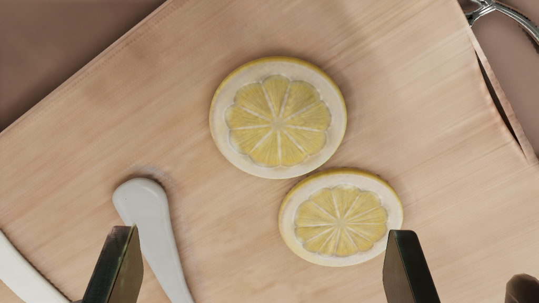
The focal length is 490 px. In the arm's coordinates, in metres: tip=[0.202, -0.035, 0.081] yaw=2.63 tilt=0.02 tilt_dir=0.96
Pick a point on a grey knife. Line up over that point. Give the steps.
Grey knife: at (154, 225)
Where the gripper would land: (268, 134)
Gap right in the image: about -0.055 m
Gap up in the image: about -0.049 m
Image right, in the arm's axes = (cos(yaw), sin(yaw)) = (cos(2.63), sin(2.63)) = (-0.872, 0.490)
Image up, in the arm's axes = (-sin(yaw), cos(yaw)) = (-0.490, -0.872)
Move = gap right * image right + gap up * image up = -0.055 * (-0.872, 0.490) + (-0.049) * (-0.490, -0.872) = (0.072, 0.016) m
New position = tip + move = (0.202, -0.035) + (0.072, 0.016) = (0.274, -0.019) m
Length of the move = sqrt(0.072^2 + 0.016^2) = 0.074 m
Lined up before the move (within 0.02 m)? 0.074 >= 0.02, so no
